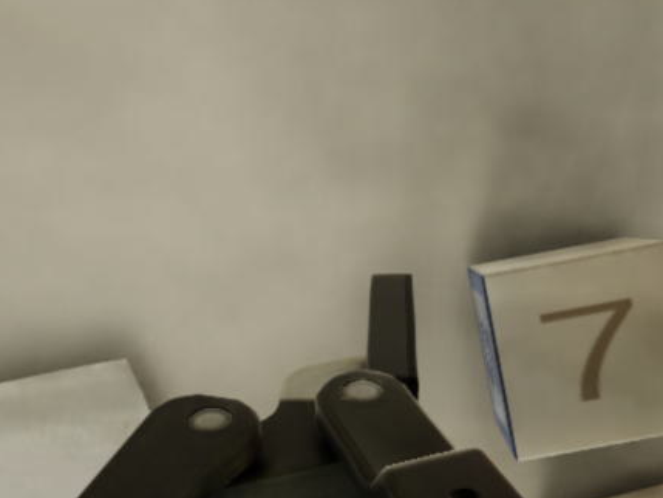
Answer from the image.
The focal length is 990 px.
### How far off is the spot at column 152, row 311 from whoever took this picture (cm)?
18.8

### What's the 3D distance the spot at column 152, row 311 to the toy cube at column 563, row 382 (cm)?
7.9

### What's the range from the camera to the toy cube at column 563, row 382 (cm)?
15.3

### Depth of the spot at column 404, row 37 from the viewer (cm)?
18.4

